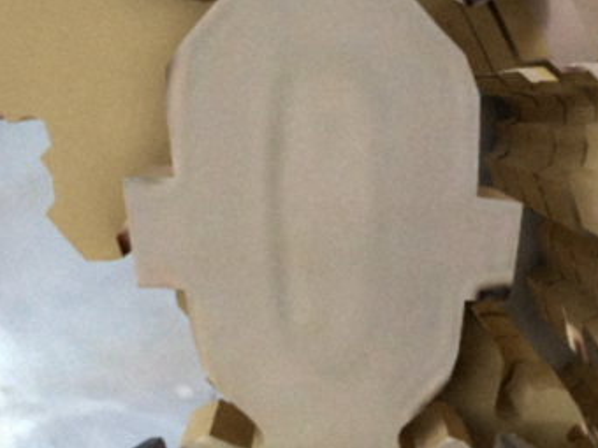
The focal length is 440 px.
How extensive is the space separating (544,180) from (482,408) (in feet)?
0.185

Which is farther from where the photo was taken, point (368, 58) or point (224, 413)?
point (224, 413)

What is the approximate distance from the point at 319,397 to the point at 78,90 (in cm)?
7.3

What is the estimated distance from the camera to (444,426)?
0.264ft

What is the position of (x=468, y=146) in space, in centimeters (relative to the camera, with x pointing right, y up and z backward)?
(2.5, 1.2, -6.1)

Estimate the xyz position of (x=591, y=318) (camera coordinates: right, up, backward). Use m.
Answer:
(0.084, -0.025, -0.106)

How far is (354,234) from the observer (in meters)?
0.066

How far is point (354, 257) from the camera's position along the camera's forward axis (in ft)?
0.220

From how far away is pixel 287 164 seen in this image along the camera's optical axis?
0.208 ft

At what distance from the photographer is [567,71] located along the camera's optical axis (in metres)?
0.075

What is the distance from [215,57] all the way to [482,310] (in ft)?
0.350

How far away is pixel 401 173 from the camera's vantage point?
63 millimetres

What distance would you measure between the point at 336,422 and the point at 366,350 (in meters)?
0.017

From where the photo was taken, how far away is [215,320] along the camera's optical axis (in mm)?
71

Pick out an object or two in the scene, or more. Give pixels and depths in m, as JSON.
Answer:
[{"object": "notched strip", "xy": [535, 164], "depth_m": 0.102}]

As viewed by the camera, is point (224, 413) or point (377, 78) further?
point (224, 413)

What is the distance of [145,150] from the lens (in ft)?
0.251
